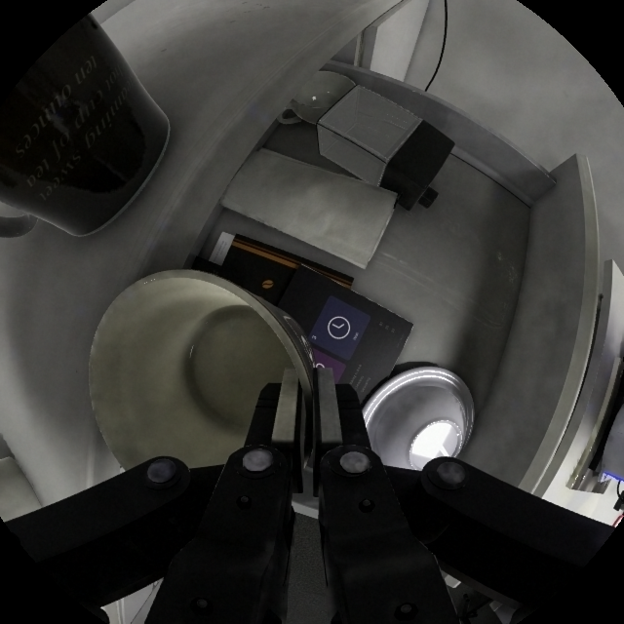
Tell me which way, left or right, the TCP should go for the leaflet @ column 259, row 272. left
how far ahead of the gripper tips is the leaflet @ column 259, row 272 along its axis around 213 millimetres
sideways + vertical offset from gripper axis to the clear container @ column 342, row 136 right 34 millimetres, then up 167 millimetres
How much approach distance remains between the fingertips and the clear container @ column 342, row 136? around 200 millimetres
